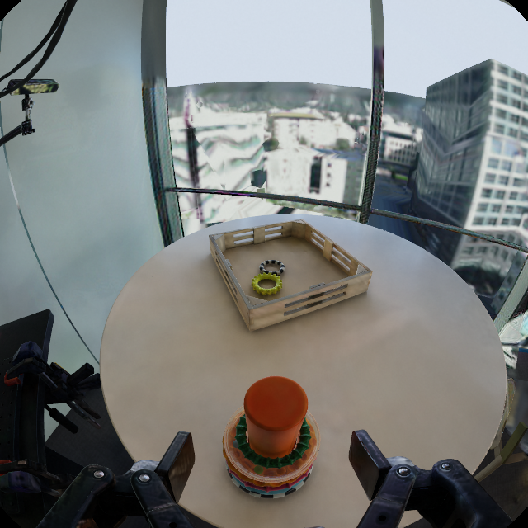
(1) In camera terms, does the TCP go up or down to point at the clear ring located at (x=313, y=443)?
Solution: down
(2) Relative to my fingertips, how far to the side is the yellow-green ring located at (x=256, y=288) in cm? Round it.
Solution: left: 2
(3) Is the green ring located at (x=283, y=462) located on the left relative to the gripper in this image? True or false?
Solution: false
(4) how far to the spot at pixel (x=290, y=350) from the fingertips
Report lengths in cm. Round it.
Solution: 28
(5) In this wrist-cam shot, is the clear ring located at (x=313, y=443) on the left or the right side of the fingers?
Solution: right
